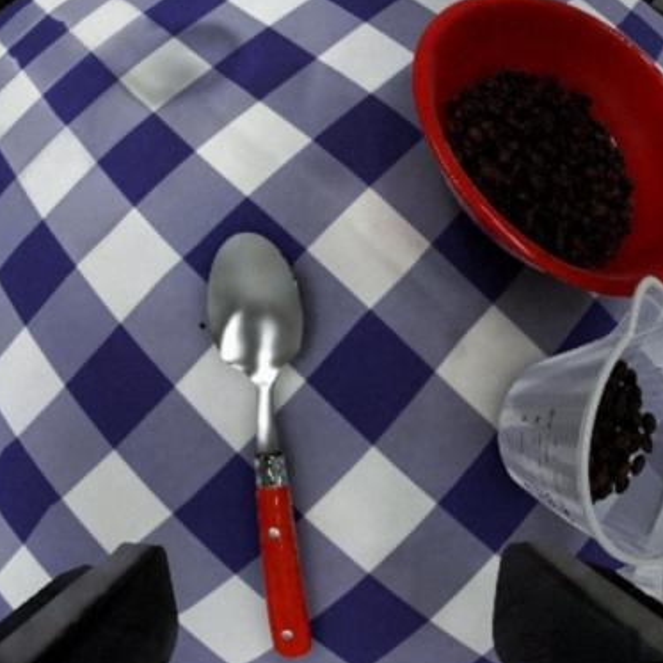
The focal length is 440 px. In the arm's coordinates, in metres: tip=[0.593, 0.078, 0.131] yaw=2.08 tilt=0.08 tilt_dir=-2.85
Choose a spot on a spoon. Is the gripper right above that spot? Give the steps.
Spoon: at (265, 320)
Spot straight below the gripper: (323, 467)
Offset right in the picture ≈ -0.024 m
Offset up in the picture ≈ 0.063 m
Picture right, in the arm's axes = (cos(yaw), sin(yaw)) = (cos(2.08), sin(2.08)) = (-0.487, 0.873)
Picture up, in the arm's axes = (-sin(yaw), cos(yaw)) = (-0.873, -0.487)
Move = offset right × picture right + offset up × picture up = -0.024 × (-0.487, 0.873) + 0.063 × (-0.873, -0.487) = (-0.043, -0.052) m
Target = tip + move = (0.593, 0.078) + (-0.043, -0.052) = (0.550, 0.026) m
Distance to move = √((-0.043)² + (-0.052)²) = 0.067 m
Lined up (within 0.02 m)? 0.067 ≥ 0.02, so no
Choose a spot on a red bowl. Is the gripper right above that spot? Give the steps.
Red bowl: at (505, 38)
Spot straight below the gripper: (323, 467)
Offset right in the picture ≈ 0.098 m
Offset up in the picture ≈ 0.208 m
Picture right, in the arm's axes = (cos(yaw), sin(yaw)) = (cos(2.08), sin(2.08)) = (-0.487, 0.873)
Picture up, in the arm's axes = (-sin(yaw), cos(yaw)) = (-0.873, -0.487)
Move = offset right × picture right + offset up × picture up = 0.098 × (-0.487, 0.873) + 0.208 × (-0.873, -0.487) = (-0.229, -0.016) m
Target = tip + move = (0.593, 0.078) + (-0.229, -0.016) = (0.364, 0.062) m
Distance to move = √((-0.229)² + (-0.016)²) = 0.230 m
Lined up (within 0.02 m)? 0.230 ≥ 0.02, so no
